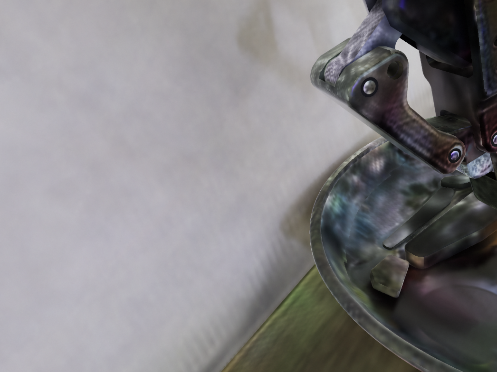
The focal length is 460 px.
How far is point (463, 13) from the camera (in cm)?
14.4
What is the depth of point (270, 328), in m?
0.273
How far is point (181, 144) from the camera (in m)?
0.225
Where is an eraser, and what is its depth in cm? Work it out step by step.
Position in the image: (385, 276)
Edge pixels: (372, 269), (403, 280)
Apparent size = sqrt((403 - 372)^2 + (280 - 269)^2) = 33 px
Real size ≈ 1.8 cm
Distance from the camera = focal length * real size / apparent size = 460 * 1.8 / 33 = 25.1 cm
